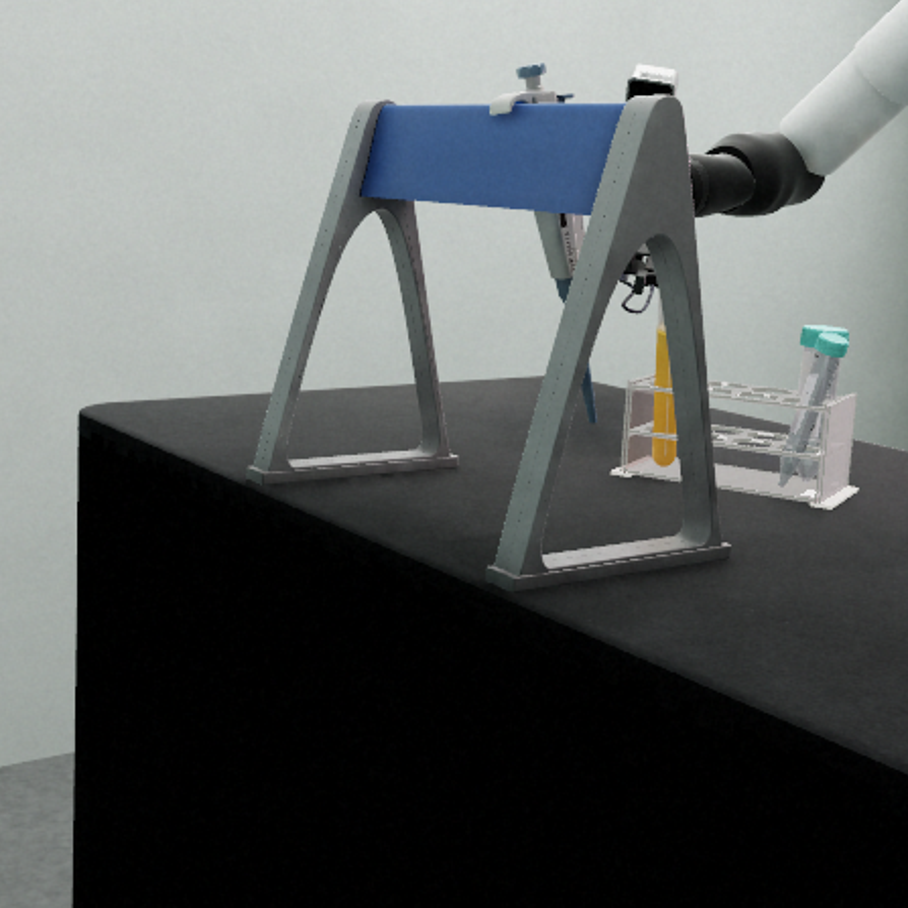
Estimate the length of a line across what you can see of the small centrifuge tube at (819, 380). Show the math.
Real size: about 3.9 cm
Edge pixels: (811, 406), (828, 355)
Size in pixels = sqrt((828 - 811)^2 + (406 - 355)^2) = 54 px
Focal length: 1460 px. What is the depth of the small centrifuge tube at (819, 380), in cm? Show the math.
Depth = focal length * real size / size in pixels = 1460 * 3.9 / 54 = 105.4 cm
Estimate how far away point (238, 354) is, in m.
2.557
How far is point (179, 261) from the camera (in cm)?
246.3
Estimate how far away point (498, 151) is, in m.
0.903
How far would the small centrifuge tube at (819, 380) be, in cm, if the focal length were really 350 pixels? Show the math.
Depth = focal length * real size / size in pixels = 350 * 3.9 / 54 = 25.3 cm
